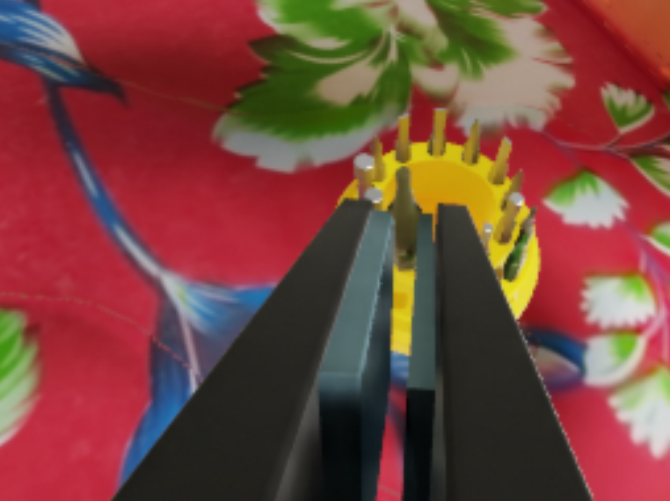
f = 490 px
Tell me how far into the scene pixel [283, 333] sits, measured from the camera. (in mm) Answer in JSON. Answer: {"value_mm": 38}
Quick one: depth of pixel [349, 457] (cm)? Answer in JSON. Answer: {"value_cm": 3.7}
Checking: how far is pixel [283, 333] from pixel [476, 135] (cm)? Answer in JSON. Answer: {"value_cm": 8.5}
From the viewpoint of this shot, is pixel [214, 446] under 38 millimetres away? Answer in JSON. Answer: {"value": true}
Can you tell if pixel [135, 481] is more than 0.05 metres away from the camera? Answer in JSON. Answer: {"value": false}
